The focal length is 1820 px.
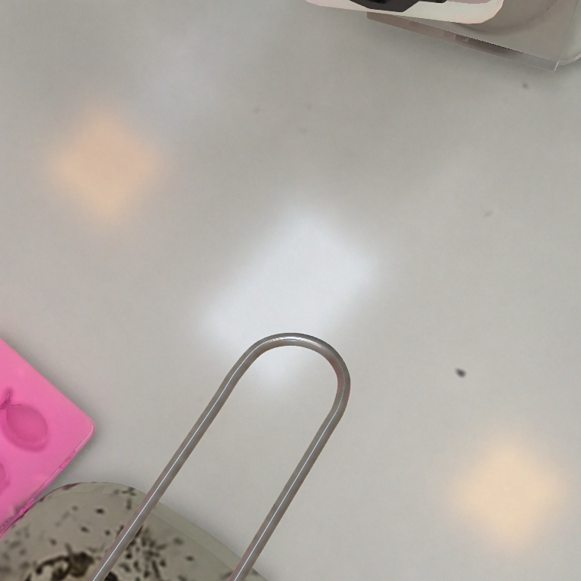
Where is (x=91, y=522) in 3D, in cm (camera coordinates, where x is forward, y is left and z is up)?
(67.0, 7.3, -8.5)

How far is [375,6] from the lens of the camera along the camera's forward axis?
65.1cm

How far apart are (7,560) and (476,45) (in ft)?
0.87

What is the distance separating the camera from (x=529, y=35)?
69.9cm

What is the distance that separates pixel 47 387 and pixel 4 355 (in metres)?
0.02

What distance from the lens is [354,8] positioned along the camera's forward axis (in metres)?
0.67

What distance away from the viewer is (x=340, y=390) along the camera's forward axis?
0.46m

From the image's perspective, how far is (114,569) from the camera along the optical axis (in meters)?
0.67

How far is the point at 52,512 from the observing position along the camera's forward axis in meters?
0.67

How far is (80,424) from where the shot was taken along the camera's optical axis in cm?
68.6

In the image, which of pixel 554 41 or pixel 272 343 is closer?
pixel 272 343

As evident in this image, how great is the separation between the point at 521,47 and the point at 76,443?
22.7 cm

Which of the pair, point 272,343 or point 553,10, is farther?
point 553,10

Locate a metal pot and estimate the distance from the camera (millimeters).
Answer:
(130,526), 444 millimeters

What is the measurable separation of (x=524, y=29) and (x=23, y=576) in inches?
11.02

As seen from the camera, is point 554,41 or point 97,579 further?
point 554,41

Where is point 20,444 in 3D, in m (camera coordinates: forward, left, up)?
(0.686, 0.102, -0.058)

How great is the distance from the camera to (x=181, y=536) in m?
0.67
